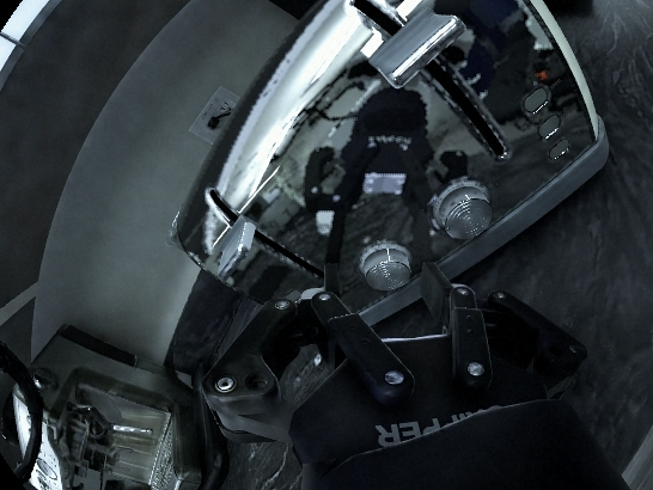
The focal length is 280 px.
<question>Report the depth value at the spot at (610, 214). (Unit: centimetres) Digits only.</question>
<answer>9.7</answer>
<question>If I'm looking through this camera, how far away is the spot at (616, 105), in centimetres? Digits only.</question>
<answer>9.9</answer>
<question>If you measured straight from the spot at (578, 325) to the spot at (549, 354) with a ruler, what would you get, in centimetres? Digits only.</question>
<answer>5.6</answer>
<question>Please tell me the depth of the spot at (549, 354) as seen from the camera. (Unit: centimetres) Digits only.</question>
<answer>7.0</answer>
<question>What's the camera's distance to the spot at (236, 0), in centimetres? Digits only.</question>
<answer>41.6</answer>
